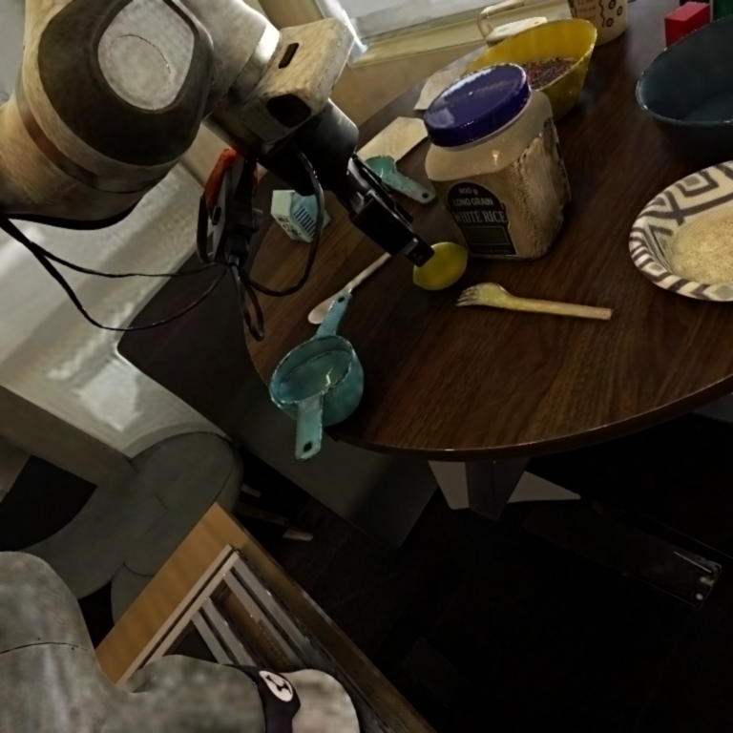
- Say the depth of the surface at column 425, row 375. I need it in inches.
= 19
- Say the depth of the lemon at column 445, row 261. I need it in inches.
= 20
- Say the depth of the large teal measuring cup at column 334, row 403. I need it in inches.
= 18
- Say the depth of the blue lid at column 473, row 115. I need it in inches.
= 16
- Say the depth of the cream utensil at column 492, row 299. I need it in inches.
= 19
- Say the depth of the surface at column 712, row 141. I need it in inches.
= 17
